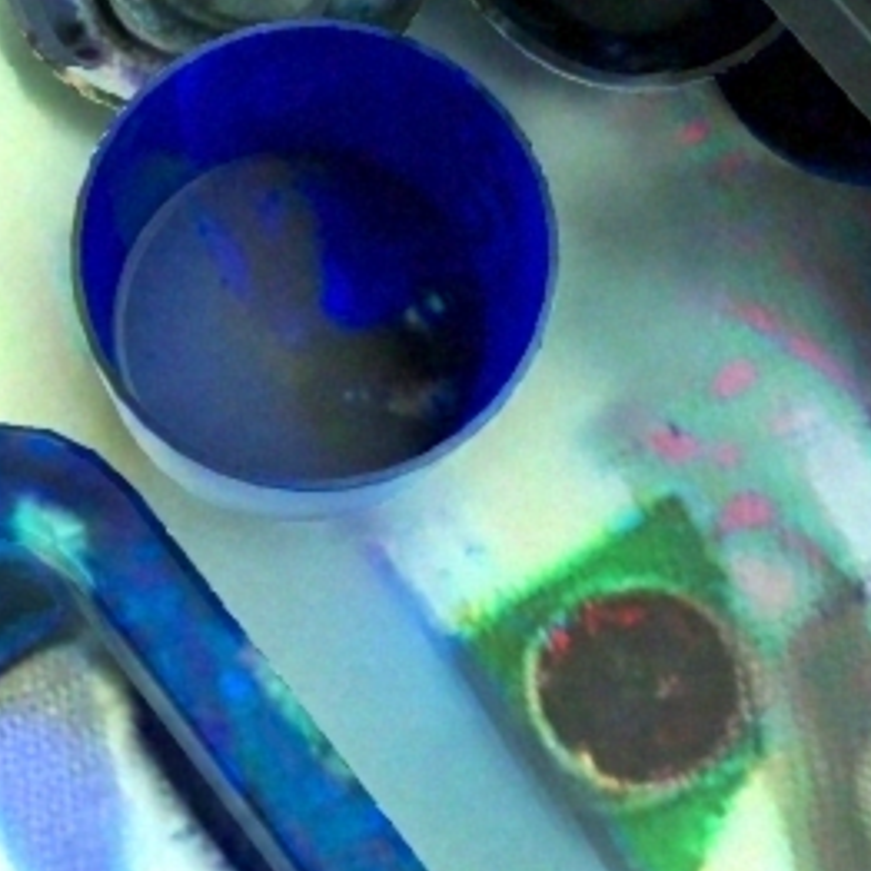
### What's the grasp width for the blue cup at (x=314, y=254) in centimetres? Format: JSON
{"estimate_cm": 7.6}

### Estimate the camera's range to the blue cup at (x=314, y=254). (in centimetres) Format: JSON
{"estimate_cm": 26.1}

